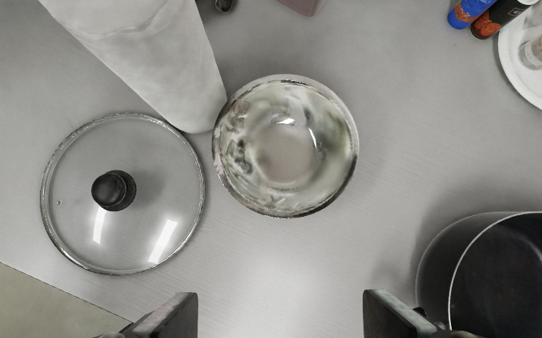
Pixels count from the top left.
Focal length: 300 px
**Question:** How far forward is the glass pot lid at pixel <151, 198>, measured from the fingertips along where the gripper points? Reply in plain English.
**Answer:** That'd be 32.4 centimetres.

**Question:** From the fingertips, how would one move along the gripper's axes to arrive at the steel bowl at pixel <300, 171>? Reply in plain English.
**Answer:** 4.3 centimetres to the right, 9.6 centimetres up and 35.6 centimetres forward from the fingertips.

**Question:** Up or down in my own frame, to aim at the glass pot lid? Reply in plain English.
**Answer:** I'd say up.

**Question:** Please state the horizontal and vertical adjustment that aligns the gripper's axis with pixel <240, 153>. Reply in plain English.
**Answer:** Translate 5.1 centimetres to the left and 12.2 centimetres up.

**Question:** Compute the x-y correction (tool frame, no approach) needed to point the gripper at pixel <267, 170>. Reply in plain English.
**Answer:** I'd say 0.9 centimetres to the left and 9.7 centimetres up.

